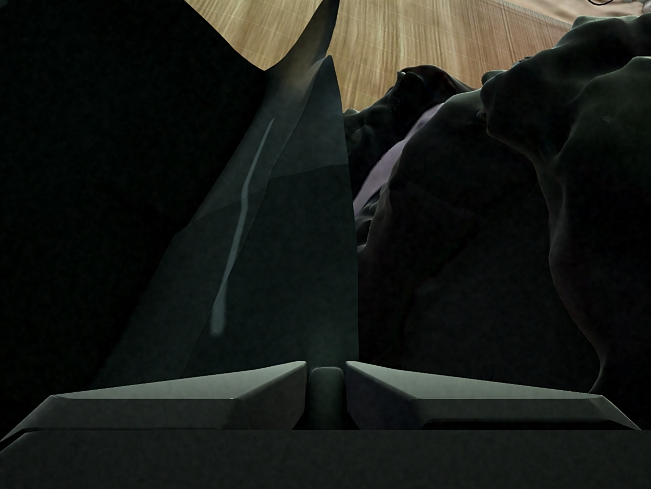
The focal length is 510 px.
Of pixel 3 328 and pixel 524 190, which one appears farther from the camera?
pixel 524 190

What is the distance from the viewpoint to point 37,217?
292 mm

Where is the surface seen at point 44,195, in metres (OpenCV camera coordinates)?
(-0.162, -0.028, 0.295)

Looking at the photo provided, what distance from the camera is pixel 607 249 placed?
0.206 metres

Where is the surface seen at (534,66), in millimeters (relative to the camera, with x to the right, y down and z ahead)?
(115, -98, 283)

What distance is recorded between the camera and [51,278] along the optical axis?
294 mm

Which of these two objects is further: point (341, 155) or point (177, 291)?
point (177, 291)

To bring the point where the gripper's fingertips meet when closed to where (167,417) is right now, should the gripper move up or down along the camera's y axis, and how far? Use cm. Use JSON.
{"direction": "up", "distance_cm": 2.0}

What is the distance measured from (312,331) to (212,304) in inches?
2.54

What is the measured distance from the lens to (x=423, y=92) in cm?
54.7

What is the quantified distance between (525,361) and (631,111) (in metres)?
0.128

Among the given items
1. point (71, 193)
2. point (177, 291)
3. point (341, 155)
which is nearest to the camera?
point (341, 155)

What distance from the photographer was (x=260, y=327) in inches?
6.48

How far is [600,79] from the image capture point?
25.5cm

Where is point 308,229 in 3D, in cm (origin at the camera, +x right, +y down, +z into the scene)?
(-0.6, -0.5, 16.8)

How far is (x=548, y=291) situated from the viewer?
276 millimetres

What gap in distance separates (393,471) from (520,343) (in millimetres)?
254

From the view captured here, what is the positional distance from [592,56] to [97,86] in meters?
0.288

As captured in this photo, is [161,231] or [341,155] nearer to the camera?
[341,155]

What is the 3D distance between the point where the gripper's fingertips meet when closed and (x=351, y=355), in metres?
0.010

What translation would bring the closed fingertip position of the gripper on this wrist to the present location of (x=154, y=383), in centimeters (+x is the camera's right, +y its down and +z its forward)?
(-2.0, -1.8, -6.0)

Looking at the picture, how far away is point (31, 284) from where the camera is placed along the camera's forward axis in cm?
28.7

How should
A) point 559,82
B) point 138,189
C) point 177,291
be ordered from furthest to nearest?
point 138,189
point 559,82
point 177,291

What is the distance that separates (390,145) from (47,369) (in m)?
0.367

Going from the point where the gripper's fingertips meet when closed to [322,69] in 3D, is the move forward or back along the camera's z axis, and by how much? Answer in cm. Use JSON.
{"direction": "forward", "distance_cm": 9.9}

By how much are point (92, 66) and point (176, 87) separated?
0.052m

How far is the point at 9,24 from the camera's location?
0.290 meters
